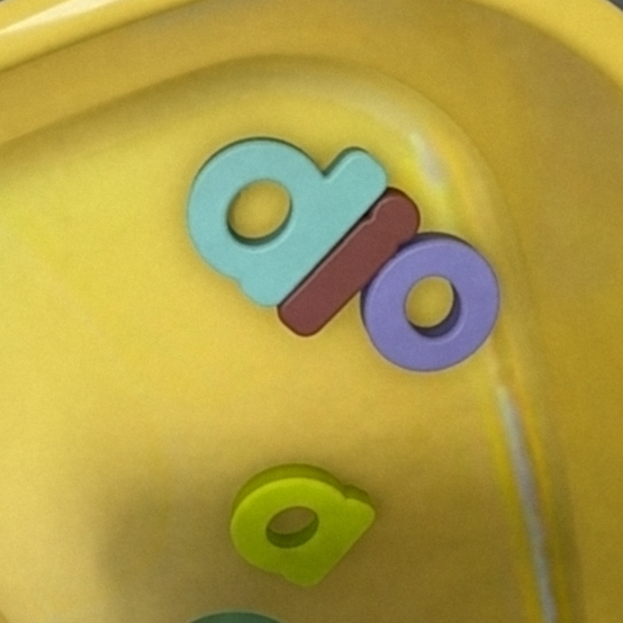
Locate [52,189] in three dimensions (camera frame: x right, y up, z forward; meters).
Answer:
(-0.044, 0.020, 0.115)

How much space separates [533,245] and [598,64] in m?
0.06

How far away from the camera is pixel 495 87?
0.271 feet

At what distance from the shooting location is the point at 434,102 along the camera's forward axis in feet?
0.35

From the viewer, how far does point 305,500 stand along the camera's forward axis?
0.440 feet

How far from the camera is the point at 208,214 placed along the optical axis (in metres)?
0.11

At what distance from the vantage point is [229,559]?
14.7 centimetres

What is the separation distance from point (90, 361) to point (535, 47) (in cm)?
9.5

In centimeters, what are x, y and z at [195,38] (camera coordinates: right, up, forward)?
(-1.2, 2.9, 7.3)

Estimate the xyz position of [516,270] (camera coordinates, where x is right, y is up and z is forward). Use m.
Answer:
(0.036, 0.006, 0.123)

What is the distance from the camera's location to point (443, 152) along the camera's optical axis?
118 millimetres

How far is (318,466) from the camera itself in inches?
5.50

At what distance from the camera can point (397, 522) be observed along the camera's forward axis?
14.7cm

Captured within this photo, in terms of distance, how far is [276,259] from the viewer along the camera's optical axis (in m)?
0.12

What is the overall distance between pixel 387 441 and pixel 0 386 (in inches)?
2.91

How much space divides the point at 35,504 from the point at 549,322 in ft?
0.34
